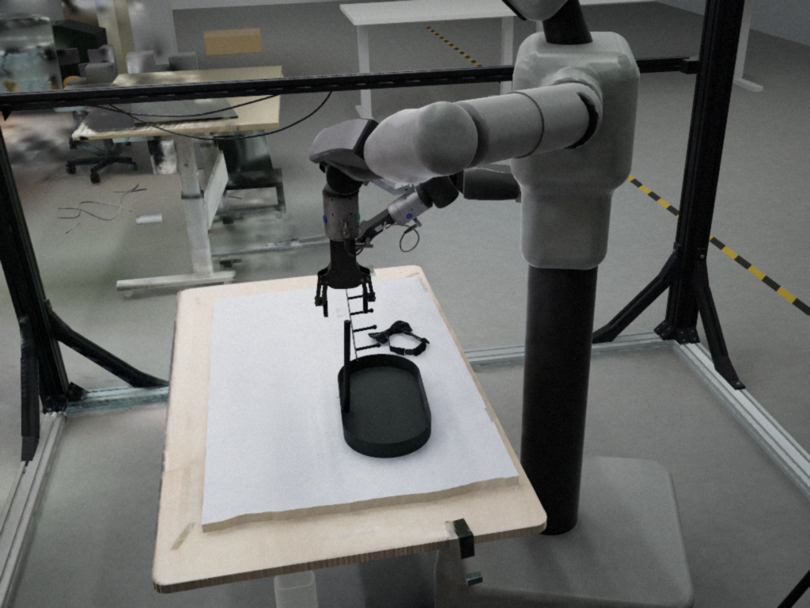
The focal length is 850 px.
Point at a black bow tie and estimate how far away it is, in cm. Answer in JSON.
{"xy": [395, 329], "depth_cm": 181.2}
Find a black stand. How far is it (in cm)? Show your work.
Location: (395, 391)
Edges: (337, 376), (418, 368)
Size in the image = sqrt((418 - 337)^2 + (376 - 368)^2) = 81 px
True size: about 15.6 cm
Depth = focal length * true size / size in the image = 850 * 15.6 / 81 = 163.7 cm
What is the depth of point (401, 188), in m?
1.822
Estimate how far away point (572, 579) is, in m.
1.695
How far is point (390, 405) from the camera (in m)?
1.569
